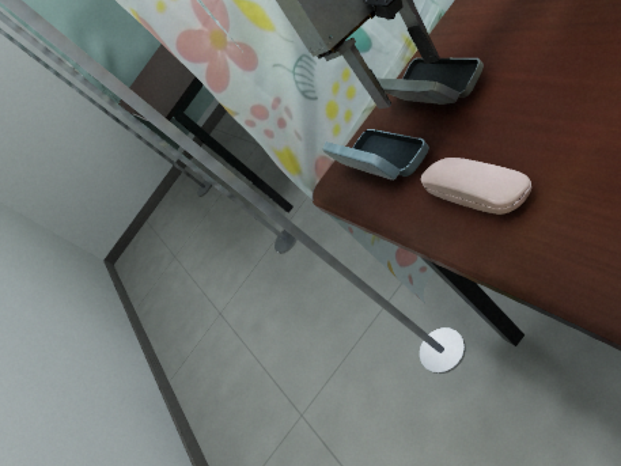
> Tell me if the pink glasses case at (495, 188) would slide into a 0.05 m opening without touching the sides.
no
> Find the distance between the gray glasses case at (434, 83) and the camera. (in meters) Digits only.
0.741
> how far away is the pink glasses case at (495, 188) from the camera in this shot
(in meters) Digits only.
0.608
